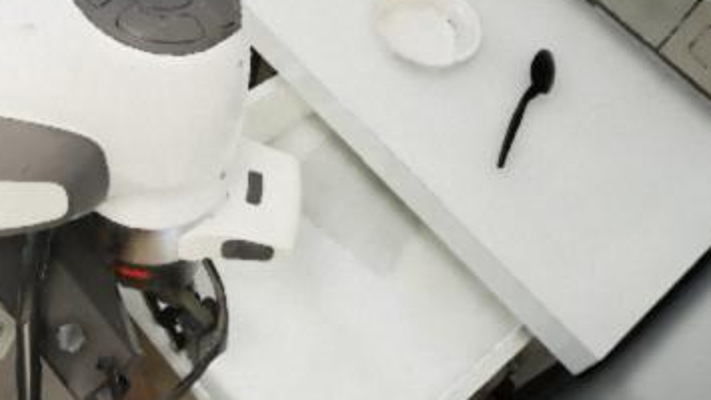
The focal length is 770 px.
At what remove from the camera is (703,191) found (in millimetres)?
664

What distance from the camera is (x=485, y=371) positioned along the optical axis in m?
0.60

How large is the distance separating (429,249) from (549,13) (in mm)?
244

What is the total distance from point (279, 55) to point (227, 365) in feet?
0.88

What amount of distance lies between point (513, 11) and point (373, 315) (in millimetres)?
305

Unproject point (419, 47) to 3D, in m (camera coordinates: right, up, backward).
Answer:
(0.054, 0.130, -0.670)

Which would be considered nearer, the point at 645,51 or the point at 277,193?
the point at 277,193

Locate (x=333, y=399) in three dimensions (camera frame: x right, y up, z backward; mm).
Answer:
(-19, -171, -650)

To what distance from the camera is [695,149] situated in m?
0.69

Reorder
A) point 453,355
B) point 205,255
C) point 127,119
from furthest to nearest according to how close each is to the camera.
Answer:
point 453,355, point 205,255, point 127,119

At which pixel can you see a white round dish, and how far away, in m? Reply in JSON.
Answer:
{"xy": [415, 23], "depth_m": 0.683}

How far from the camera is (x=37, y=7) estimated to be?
289 mm

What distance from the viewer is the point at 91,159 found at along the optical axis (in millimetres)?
316

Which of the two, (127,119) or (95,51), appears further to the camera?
(127,119)

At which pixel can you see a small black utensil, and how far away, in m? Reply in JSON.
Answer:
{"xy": [543, 65], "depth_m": 0.667}

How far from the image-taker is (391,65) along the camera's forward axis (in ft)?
2.14

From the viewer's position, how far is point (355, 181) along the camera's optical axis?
30.22 inches

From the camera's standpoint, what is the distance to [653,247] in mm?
622

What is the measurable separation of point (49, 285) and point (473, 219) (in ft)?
1.05
